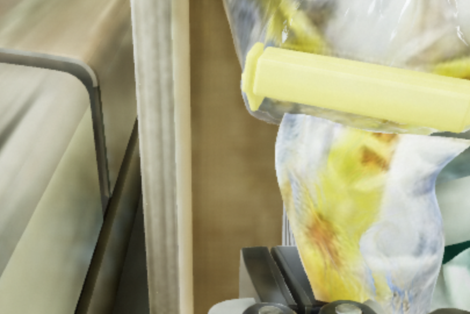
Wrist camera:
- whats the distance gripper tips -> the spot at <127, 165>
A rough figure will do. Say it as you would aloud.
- Twenty-one centimetres
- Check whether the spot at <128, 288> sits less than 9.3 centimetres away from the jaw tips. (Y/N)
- N
